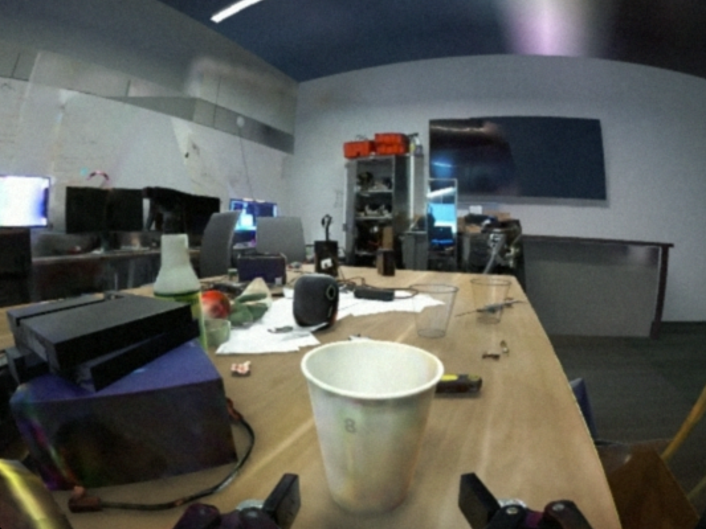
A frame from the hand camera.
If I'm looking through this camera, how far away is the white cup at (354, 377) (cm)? 23.0 cm
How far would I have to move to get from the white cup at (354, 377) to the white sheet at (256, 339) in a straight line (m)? 0.355 m
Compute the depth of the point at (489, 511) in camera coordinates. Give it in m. 0.093 m
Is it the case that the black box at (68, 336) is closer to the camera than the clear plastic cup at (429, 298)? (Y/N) Y
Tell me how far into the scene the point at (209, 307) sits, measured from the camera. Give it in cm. 56.4 cm
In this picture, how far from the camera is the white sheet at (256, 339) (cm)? 53.7 cm
